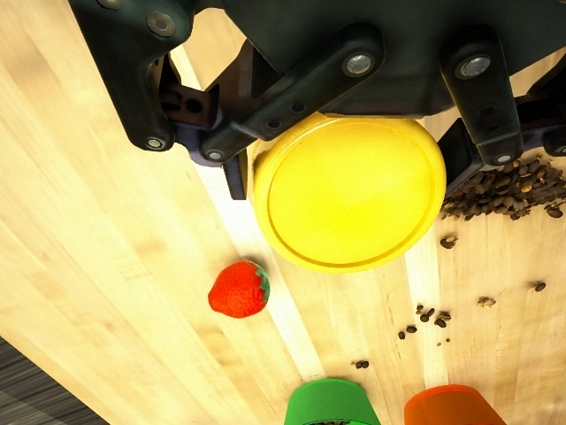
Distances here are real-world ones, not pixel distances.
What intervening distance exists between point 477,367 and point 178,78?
427 mm

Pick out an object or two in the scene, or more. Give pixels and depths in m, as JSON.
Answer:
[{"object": "green bowl", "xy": [307, 398], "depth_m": 0.355}, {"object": "spilt beans", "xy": [505, 180], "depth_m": 0.227}, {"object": "red toy", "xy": [227, 297], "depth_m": 0.244}]

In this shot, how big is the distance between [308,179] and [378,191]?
0.098ft

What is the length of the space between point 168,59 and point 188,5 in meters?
0.040

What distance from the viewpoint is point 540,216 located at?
262 millimetres

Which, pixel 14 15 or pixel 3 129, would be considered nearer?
pixel 14 15

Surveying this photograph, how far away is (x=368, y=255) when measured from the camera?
152mm

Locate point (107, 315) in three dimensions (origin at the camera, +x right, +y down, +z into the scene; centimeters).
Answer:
(-16.5, 9.7, 30.8)

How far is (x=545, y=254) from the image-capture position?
0.284 m

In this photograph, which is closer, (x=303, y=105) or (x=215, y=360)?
(x=303, y=105)

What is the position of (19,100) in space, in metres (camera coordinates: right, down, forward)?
(-0.163, -0.069, 0.203)

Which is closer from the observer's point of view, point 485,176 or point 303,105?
point 303,105

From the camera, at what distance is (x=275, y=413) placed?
0.413m

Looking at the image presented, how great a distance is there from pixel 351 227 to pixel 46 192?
22.3cm

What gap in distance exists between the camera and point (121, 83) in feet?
0.263

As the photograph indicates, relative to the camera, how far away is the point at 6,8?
17.7cm

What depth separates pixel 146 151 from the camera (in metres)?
0.223

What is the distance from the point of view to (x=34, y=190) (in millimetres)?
236
